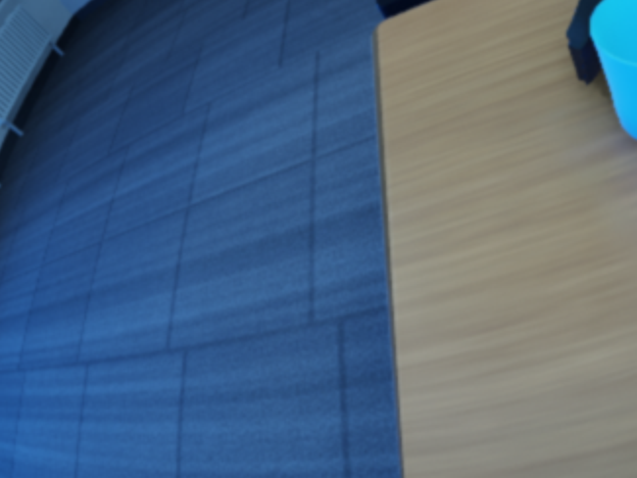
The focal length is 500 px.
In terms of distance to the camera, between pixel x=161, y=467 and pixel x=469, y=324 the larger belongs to pixel x=161, y=467.
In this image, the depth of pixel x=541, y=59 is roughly 0.215 m.
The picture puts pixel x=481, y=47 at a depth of 0.240 m.
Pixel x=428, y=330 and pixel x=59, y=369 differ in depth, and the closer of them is pixel x=428, y=330.
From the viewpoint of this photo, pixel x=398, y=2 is 0.341 m away.
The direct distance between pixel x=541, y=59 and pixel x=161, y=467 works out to 1.357 m.
